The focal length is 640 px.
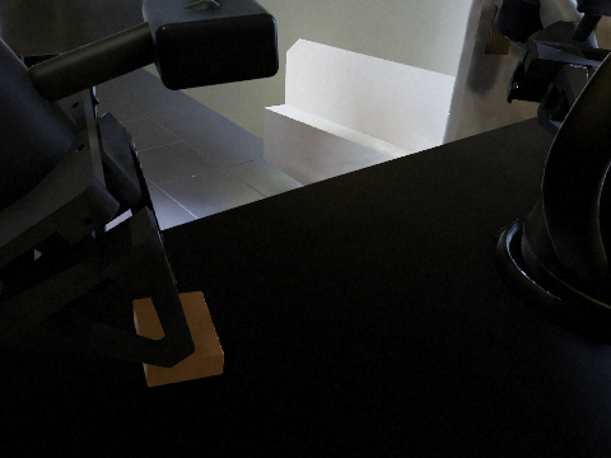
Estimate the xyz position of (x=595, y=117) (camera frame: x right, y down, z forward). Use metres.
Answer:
(0.142, -0.055, 0.309)

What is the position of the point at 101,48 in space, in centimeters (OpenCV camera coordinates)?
(-7.0, -6.2, 22.2)

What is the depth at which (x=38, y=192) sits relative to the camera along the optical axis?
0.697 ft

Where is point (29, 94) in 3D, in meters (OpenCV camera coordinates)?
(-0.092, -0.045, 0.216)

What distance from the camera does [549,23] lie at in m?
0.599

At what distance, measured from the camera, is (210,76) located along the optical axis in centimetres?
22.2

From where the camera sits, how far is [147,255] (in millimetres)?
222

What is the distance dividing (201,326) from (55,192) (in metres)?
0.117

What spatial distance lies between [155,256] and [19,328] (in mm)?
51

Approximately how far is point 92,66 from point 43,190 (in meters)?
0.046

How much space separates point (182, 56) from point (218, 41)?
0.013m

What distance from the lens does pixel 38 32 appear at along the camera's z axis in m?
0.694

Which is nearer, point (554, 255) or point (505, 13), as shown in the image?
point (554, 255)

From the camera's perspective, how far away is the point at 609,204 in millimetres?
363

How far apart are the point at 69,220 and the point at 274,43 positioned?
9.1 centimetres

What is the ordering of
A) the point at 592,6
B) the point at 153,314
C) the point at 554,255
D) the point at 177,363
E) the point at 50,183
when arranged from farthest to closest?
the point at 592,6, the point at 554,255, the point at 153,314, the point at 177,363, the point at 50,183

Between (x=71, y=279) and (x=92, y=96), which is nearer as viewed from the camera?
(x=71, y=279)

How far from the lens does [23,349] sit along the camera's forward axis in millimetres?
228

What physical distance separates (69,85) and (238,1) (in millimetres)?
67

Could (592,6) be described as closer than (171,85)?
No

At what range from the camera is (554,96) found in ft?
1.851

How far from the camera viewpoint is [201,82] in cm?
22.2

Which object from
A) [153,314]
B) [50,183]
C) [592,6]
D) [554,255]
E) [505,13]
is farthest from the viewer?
[505,13]
